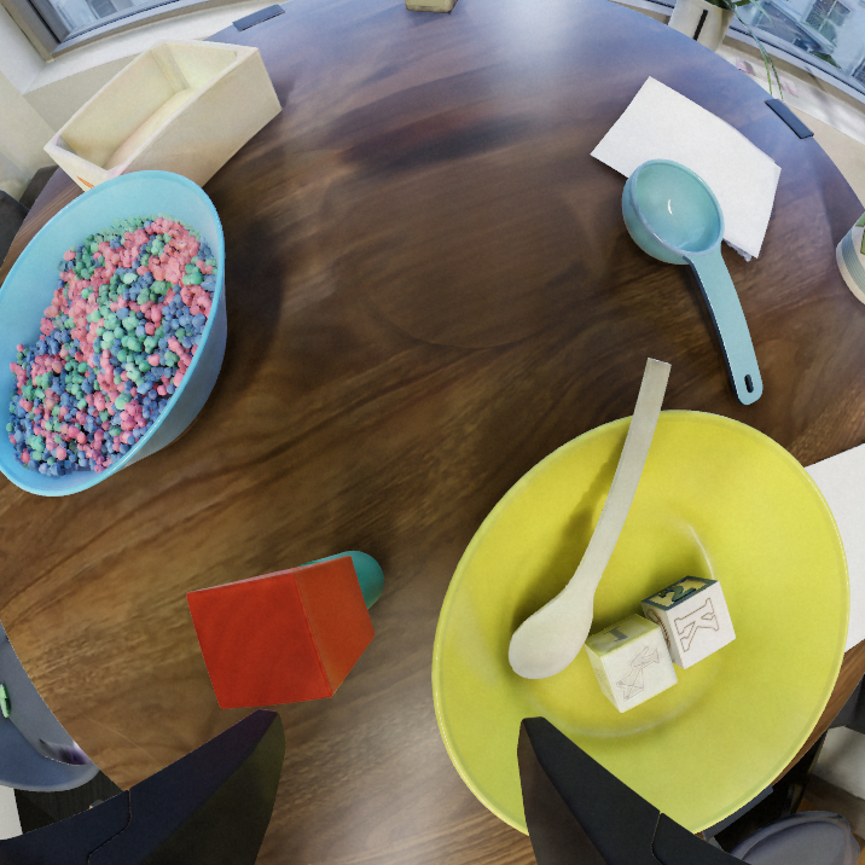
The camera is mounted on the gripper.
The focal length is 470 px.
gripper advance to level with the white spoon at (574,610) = 10.5 cm.
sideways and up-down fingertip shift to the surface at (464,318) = 2.3 cm right; 9.9 cm up.
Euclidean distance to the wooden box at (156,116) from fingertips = 44.0 cm.
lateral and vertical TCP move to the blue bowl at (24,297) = 23.8 cm left; 12.3 cm up.
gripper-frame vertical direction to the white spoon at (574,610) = Down.
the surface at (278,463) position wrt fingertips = 6.9 cm left; 2.7 cm up; 15.0 cm forward.
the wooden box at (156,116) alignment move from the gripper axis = 22.4 cm left; 29.6 cm up.
